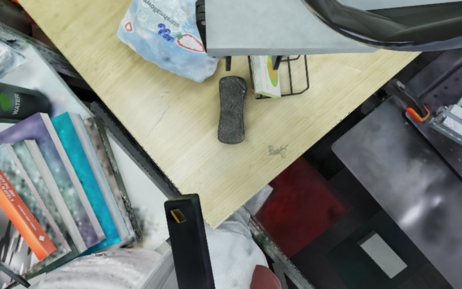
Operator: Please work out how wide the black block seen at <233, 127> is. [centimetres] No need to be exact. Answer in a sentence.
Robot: A gripper closing on the black block seen at <233, 127> needs an opening of about 4 cm.
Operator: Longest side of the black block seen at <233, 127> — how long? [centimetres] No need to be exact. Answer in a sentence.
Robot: At full length, the black block seen at <233, 127> measures close to 13 cm.
